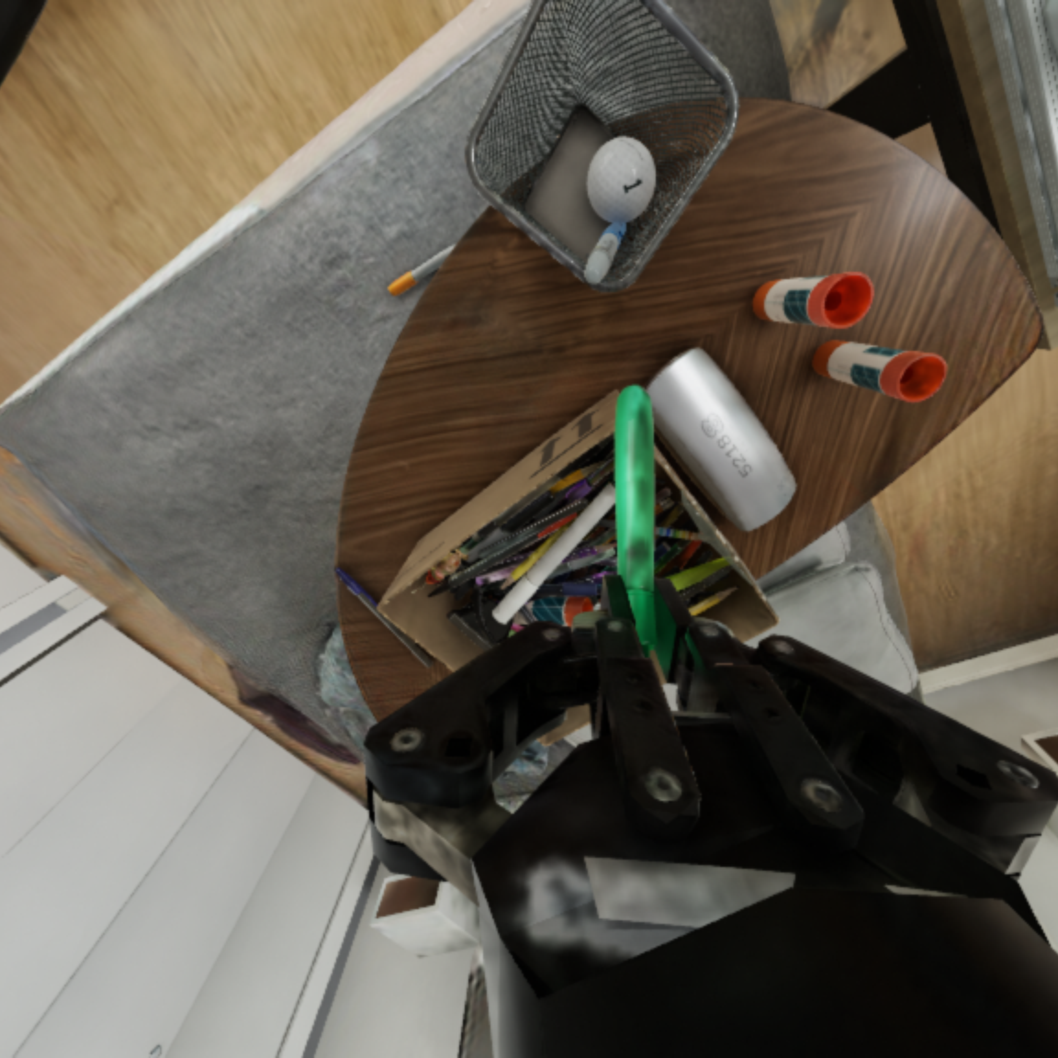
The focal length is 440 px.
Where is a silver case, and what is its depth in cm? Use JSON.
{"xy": [717, 463], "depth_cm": 35.0}
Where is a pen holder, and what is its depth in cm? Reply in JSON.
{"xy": [575, 217], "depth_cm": 30.4}
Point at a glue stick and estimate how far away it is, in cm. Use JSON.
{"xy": [810, 303], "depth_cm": 24.8}
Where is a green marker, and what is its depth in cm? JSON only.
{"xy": [630, 518], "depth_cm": 17.2}
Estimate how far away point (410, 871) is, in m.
0.082
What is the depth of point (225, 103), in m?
1.001
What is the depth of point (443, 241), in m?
0.719
